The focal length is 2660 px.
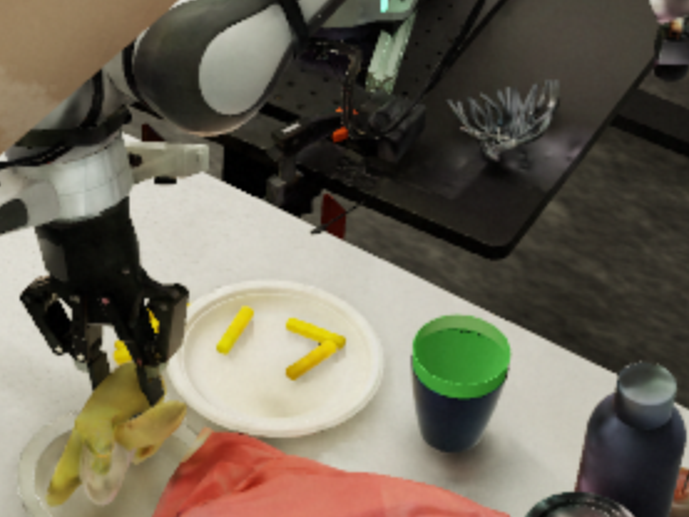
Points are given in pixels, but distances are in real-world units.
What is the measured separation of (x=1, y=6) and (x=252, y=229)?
784mm

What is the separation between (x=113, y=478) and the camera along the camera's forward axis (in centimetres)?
202.6

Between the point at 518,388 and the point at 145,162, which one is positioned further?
the point at 518,388

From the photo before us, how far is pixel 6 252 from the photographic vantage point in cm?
227.9

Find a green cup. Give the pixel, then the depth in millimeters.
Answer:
(448, 356), 2150 millimeters

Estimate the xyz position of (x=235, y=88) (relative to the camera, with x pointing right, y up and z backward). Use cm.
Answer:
(-7.8, 12.1, -190.1)

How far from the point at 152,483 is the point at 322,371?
0.608ft

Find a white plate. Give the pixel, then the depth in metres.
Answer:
(242, 376), 2.189 metres

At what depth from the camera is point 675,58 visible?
2.121 meters

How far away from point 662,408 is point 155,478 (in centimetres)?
43.4

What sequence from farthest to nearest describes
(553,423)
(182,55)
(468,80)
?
(468,80), (553,423), (182,55)

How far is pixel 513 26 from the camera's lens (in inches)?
109.12

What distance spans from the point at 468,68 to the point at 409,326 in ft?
1.764

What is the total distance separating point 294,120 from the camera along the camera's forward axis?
2.622 m

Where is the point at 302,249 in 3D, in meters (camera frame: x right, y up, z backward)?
(-0.037, 0.007, -2.305)

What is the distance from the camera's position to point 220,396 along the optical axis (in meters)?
2.171

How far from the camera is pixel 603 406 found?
1935 mm

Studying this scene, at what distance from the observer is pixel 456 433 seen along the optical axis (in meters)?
2.118

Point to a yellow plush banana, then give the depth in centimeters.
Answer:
[103,453], 200.5 centimeters

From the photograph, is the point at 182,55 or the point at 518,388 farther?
the point at 518,388
